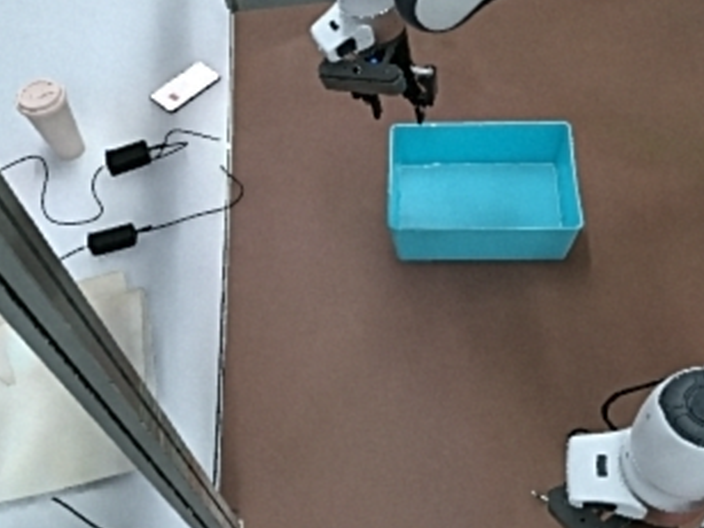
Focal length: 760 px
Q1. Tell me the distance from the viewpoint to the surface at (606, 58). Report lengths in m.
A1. 1.60 m

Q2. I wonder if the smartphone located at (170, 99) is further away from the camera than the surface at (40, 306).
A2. yep

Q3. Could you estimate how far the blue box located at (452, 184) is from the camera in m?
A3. 1.43 m

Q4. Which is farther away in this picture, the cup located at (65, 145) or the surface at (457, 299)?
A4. the cup located at (65, 145)

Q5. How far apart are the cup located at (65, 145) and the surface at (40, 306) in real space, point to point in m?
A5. 1.08 m

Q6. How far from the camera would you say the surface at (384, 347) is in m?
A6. 1.25 m

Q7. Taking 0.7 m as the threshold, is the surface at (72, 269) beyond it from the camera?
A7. yep

